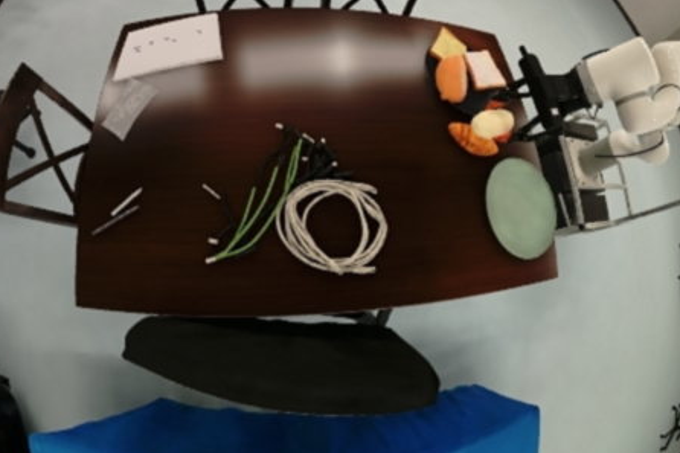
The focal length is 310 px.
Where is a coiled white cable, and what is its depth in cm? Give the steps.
Position in the image: (307, 188)
Edge pixels: (276, 227), (386, 227)
Size in pixels = 386 − 276 = 110 px
Physical size ≈ 22.4 cm
Distance = focal length × physical size ÷ size in pixels = 310 × 22.4 ÷ 110 = 63.1 cm
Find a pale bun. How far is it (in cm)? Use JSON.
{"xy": [490, 124], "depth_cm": 57.2}
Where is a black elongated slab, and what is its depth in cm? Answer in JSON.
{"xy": [235, 374], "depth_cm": 44.9}
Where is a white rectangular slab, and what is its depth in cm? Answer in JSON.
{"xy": [170, 37], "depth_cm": 71.5}
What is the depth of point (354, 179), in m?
0.655
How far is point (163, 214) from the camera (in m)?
0.613
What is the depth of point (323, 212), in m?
0.634
